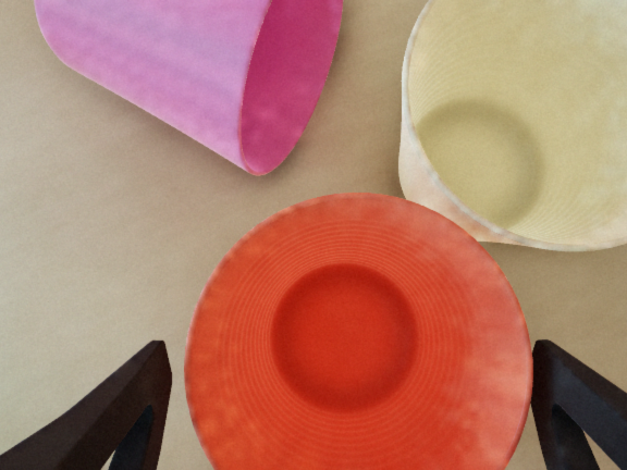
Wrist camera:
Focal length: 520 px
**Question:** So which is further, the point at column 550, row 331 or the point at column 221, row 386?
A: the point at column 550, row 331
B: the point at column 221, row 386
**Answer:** A

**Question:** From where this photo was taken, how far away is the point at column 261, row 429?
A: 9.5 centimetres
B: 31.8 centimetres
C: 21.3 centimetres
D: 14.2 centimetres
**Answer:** D

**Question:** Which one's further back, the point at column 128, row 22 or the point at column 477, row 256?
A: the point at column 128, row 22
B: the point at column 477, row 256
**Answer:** A

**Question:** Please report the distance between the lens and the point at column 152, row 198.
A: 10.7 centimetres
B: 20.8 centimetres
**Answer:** B

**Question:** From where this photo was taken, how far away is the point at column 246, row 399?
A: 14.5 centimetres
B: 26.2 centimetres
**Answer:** A

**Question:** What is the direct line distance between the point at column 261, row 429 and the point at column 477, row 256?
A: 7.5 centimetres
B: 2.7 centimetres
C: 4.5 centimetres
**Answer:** A

